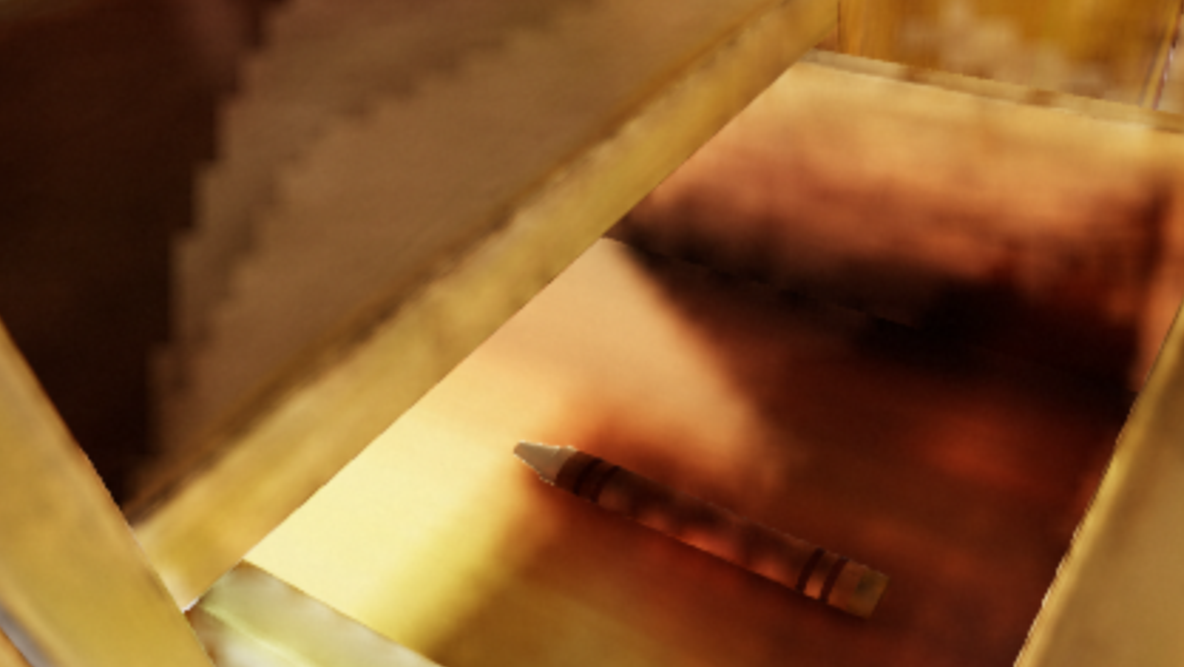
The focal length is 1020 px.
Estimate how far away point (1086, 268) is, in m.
0.229
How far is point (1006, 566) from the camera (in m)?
0.207
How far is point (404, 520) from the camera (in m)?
0.227
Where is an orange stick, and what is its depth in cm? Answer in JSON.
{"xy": [821, 566], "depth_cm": 20.3}
